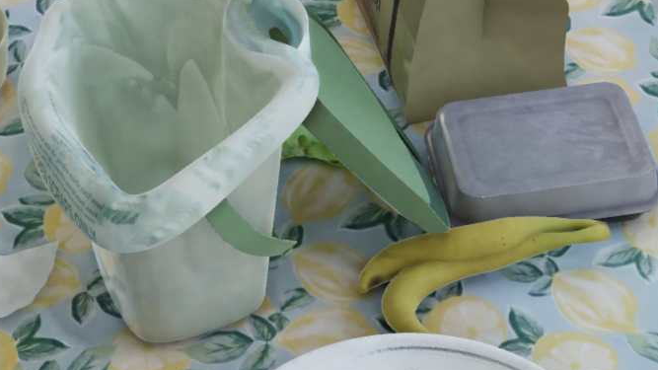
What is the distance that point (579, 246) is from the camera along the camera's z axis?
4.743 ft

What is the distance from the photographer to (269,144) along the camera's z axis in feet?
4.078

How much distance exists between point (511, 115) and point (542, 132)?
0.035 meters

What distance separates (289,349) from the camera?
1379mm

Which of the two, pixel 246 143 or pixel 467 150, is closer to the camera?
pixel 246 143

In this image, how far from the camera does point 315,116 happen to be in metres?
1.281

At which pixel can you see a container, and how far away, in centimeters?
(140, 87), 144.6 centimeters

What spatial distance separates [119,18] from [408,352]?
39.2 cm

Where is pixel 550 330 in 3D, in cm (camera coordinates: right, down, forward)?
(19.0, 12.4, 137.8)

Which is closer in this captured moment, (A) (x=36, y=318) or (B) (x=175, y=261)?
(B) (x=175, y=261)

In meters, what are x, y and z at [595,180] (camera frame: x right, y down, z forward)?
(0.235, -0.004, 1.417)

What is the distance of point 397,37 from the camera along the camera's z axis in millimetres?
1551

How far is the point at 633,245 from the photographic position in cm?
144.3

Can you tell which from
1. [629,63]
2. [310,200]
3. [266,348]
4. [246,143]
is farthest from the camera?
[629,63]

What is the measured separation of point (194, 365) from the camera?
1371 millimetres

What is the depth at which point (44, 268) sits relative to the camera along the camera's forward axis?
4.706 feet

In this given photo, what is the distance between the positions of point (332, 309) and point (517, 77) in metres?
0.323

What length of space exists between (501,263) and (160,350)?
304 millimetres

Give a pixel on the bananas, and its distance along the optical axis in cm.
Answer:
(498, 244), 137.9 cm
